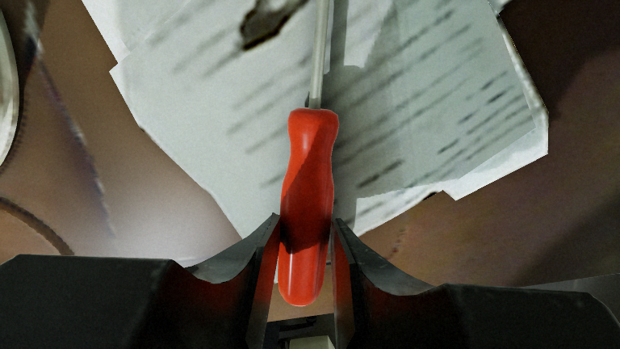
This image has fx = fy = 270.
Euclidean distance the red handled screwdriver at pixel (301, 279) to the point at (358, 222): 5.1 cm
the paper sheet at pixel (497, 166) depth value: 15.5 cm
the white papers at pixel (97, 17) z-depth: 13.3 cm
